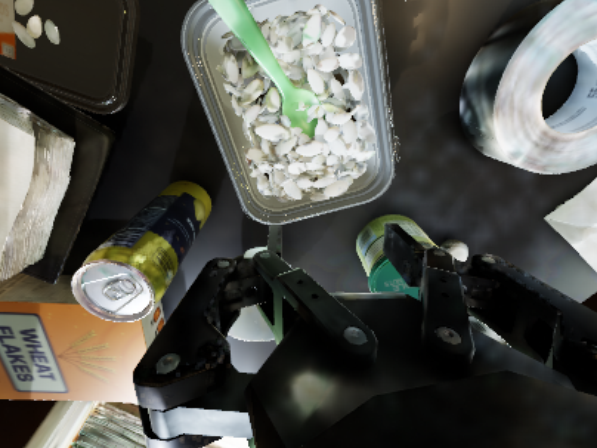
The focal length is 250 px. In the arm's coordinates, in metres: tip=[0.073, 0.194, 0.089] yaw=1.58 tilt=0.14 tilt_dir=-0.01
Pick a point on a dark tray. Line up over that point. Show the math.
Dark tray: pixel (6, 83)
Going straight down, the gripper lands at: (315, 185)
Gap right in the image: about -0.270 m
Gap up in the image: about 0.095 m
Image right, in the arm's axes = (cos(yaw), sin(yaw)) = (cos(1.58), sin(1.58)) = (-0.009, 1.000)
Image up, in the arm's axes = (-sin(yaw), cos(yaw)) = (-1.000, -0.009)
Move = gap right * image right + gap up * image up = -0.270 * (-0.009, 1.000) + 0.095 * (-1.000, -0.009) = (-0.093, -0.271) m
Target = tip + move = (0.073, 0.194) + (-0.093, -0.271) = (-0.020, -0.077) m
Distance to move = sqrt((-0.093)^2 + (-0.271)^2) = 0.287 m
Lined up to begin with (within 0.02 m)? 0.287 >= 0.02, so no
